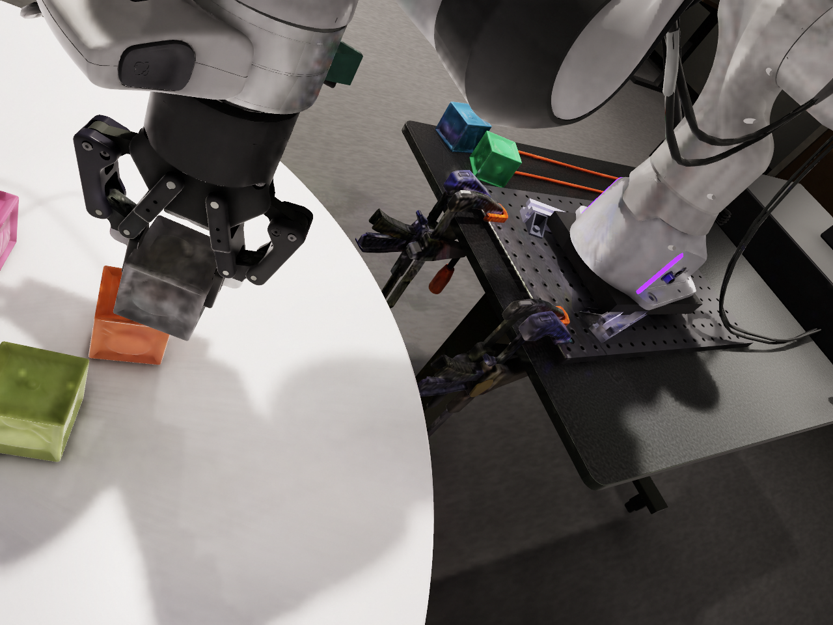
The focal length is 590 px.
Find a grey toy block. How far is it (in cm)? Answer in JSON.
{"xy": [164, 293], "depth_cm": 39.3}
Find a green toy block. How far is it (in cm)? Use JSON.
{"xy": [493, 166], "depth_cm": 88.3}
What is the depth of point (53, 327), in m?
0.469
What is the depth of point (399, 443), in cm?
55.2
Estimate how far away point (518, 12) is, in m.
0.225
